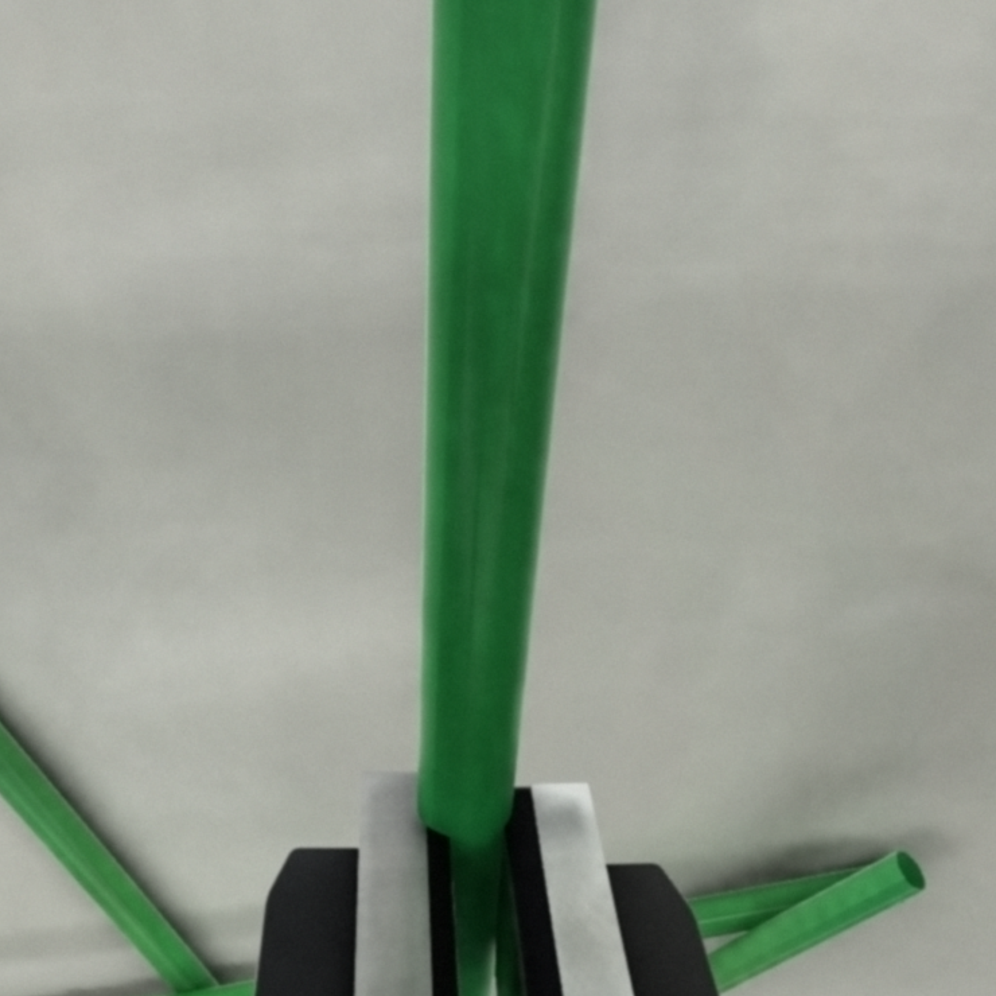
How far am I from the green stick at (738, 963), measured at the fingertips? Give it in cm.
15 cm
